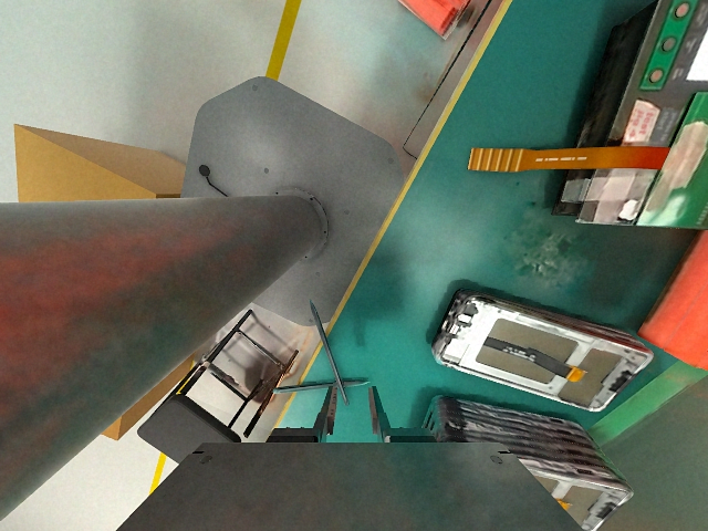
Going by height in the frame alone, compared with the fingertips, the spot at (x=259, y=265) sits higher.
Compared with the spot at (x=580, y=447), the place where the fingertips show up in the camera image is higher.
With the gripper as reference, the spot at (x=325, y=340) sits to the left.
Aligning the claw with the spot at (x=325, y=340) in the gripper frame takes 2.9 cm left and 3.5 cm up.
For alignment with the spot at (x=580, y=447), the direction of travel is right.
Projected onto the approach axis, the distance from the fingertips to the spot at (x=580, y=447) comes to 2.8 cm.
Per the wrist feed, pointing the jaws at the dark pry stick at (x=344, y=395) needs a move down.
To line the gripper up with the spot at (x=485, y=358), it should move 12.2 cm right and 2.7 cm up.
